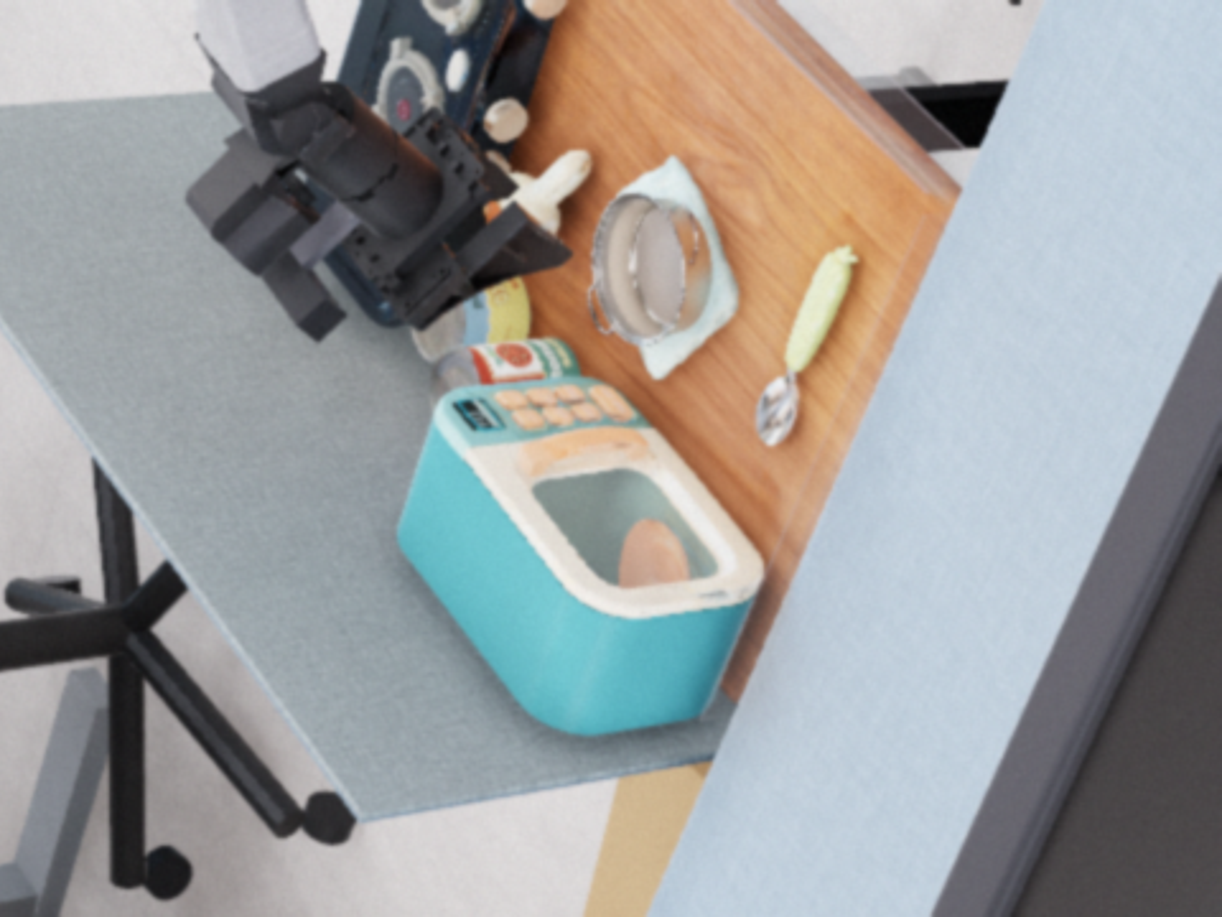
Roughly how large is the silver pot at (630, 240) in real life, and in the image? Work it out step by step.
Real size ≈ 9.8 cm
Edge pixels: (644, 345), (658, 198)
Apparent size = √((658 − 644)² + (345 − 198)²) = 148 px
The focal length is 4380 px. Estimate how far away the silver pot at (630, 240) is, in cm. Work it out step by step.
Depth = focal length × real size / apparent size = 4380 × 9.8 / 148 = 290.0 cm
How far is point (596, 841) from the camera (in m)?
4.180
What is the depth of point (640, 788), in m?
3.629
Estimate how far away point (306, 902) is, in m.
4.641
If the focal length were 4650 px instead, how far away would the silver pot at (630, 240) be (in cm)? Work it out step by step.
Depth = focal length × real size / apparent size = 4650 × 9.8 / 148 = 307.9 cm
